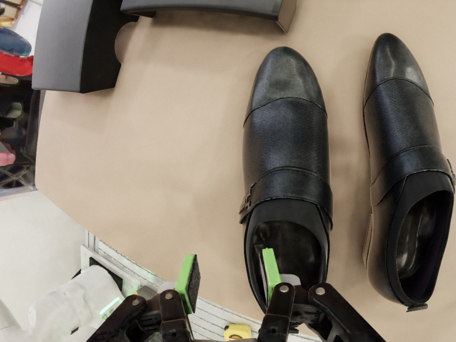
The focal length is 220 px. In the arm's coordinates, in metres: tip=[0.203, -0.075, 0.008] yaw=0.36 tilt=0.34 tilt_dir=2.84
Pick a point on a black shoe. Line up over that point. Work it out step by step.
Black shoe: at (406, 227)
Where the gripper would land: (242, 241)
Offset right in the picture ≈ 0.167 m
Offset up in the picture ≈ -0.006 m (measured parallel to the ground, though from here the point appears above the landing spot)
Picture right, in the arm's axes = (cos(yaw), sin(yaw)) = (cos(0.36), sin(0.36)) = (0.936, 0.352)
Picture up, in the arm's axes = (-sin(yaw), cos(yaw)) = (-0.352, 0.936)
Move = offset right × picture right + offset up × picture up = 0.167 × (0.936, 0.352) + (-0.006) × (-0.352, 0.936) = (0.158, 0.053) m
Target = tip + move = (0.203, -0.075) + (0.158, 0.053) = (0.361, -0.022) m
Distance to move = √(0.158² + 0.053²) = 0.167 m
Lined up to begin with (within 0.02 m)? 0.167 ≥ 0.02, so no
